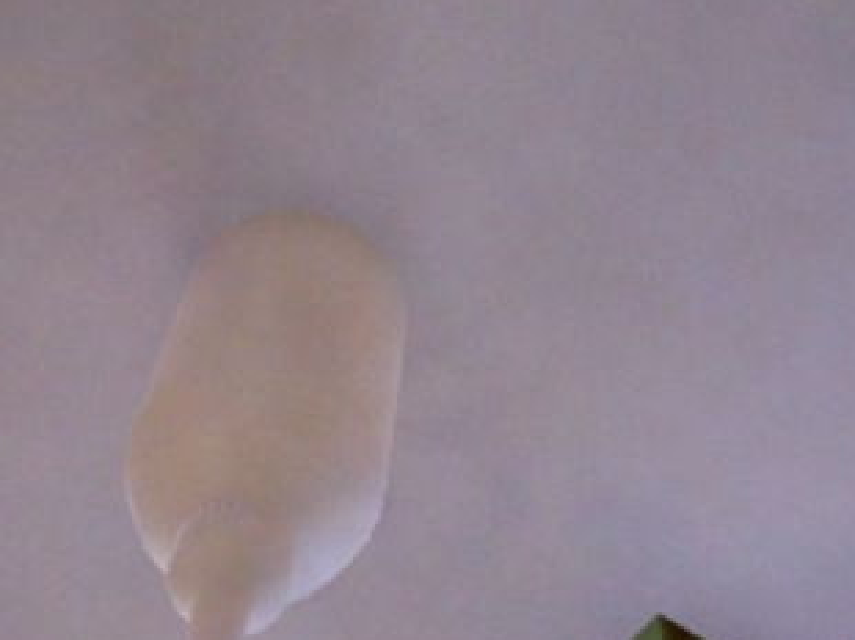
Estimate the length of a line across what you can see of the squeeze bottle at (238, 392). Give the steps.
Real size ≈ 3.5 cm
Endpoints: (154, 371), (391, 430)
Apparent size = √((391 - 154)² + (430 - 371)²) = 244 px
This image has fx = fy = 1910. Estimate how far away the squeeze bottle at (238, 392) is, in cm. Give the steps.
Depth = focal length × real size / apparent size = 1910 × 3.5 / 244 = 27.4 cm
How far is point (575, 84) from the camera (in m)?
0.304
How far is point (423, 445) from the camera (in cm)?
33.7
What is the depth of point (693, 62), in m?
0.303
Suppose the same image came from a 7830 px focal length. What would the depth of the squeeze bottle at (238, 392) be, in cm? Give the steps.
Depth = focal length × real size / apparent size = 7830 × 3.5 / 244 = 112.3 cm
